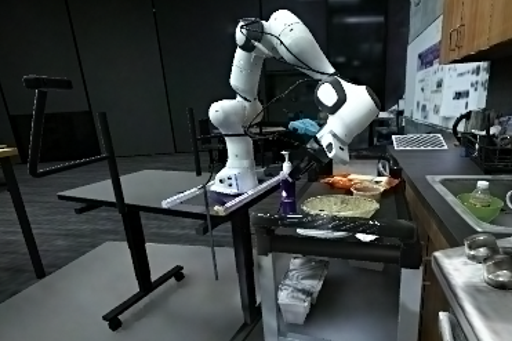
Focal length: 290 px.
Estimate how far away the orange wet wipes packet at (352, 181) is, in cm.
115.6
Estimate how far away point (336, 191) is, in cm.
121.3
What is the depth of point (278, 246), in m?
0.80
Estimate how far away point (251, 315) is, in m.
1.48
